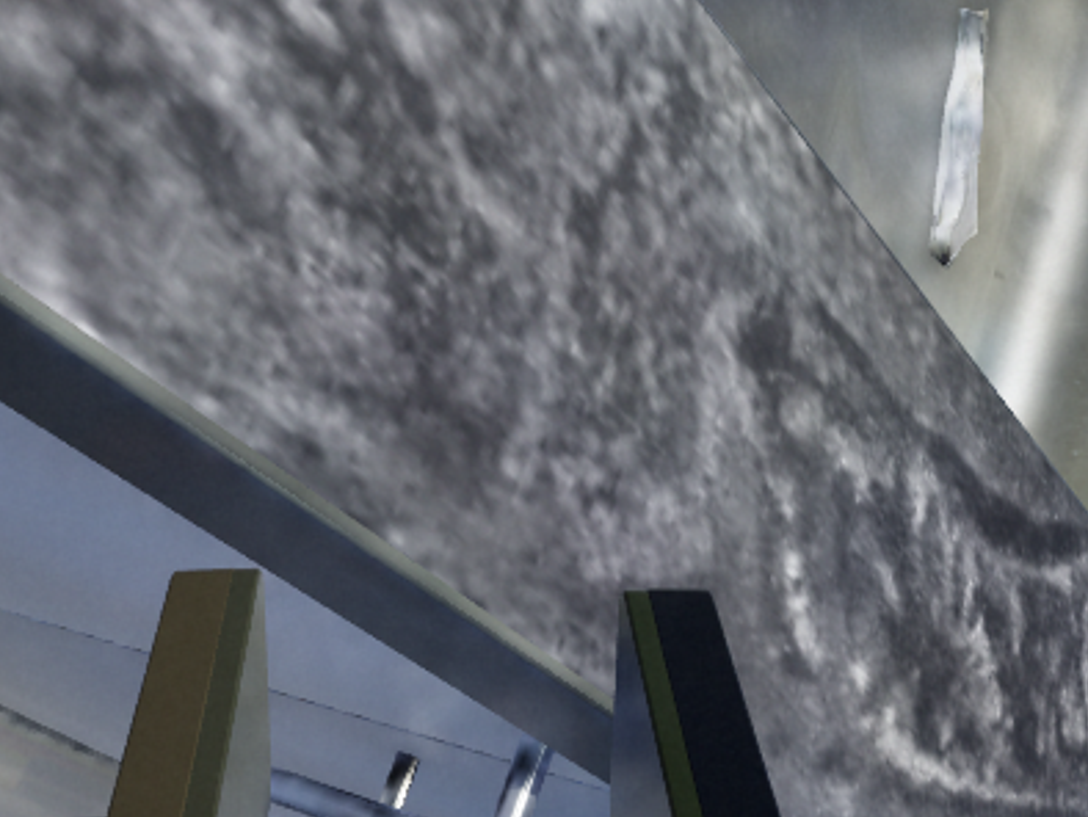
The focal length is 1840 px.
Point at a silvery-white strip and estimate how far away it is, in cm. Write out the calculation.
Location: (965, 213)
Edges: (949, 267), (978, 11)
Span in pixels = sqrt((978 - 949)^2 + (267 - 11)^2) = 258 px
Real span: about 8.9 cm
Distance from the camera = focal length * real span / span in pixels = 1840 * 8.9 / 258 = 63.5 cm
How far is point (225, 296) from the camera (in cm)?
18.7
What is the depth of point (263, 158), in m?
0.190
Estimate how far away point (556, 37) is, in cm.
22.6
